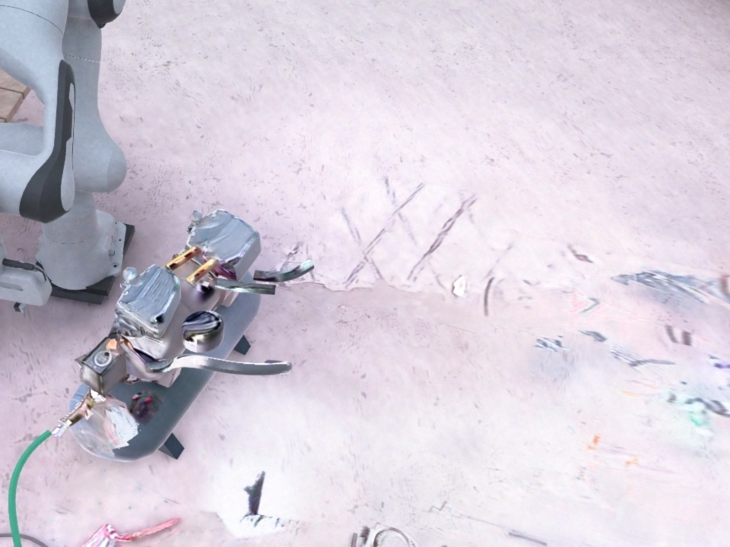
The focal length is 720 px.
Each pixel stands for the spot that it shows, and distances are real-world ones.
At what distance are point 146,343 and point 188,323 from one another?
84 mm

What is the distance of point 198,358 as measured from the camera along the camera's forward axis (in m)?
1.17

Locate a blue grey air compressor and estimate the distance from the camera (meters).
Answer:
(141, 391), 1.370 meters

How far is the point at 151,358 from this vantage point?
1.26 m

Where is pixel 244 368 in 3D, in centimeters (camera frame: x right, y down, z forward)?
(-20.1, 15.5, 119.0)

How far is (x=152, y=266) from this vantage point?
1.29 m

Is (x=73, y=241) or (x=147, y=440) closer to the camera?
(x=147, y=440)

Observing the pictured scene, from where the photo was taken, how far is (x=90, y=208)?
1508mm

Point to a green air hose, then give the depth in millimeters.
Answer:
(14, 516), 1177 millimeters

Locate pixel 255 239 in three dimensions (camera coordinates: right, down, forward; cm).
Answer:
(-20.8, -6.3, 134.6)

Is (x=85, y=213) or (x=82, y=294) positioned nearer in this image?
(x=85, y=213)

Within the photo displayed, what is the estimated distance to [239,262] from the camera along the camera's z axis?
4.324 feet

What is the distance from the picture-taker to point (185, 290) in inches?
52.32

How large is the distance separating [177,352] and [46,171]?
15.19 inches

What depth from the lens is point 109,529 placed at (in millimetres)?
1425

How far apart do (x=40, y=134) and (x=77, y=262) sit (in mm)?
316

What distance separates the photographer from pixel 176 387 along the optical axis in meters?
1.42

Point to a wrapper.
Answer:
[100,535]

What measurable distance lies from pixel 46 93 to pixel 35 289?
0.31 metres

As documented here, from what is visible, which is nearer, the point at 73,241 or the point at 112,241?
the point at 73,241
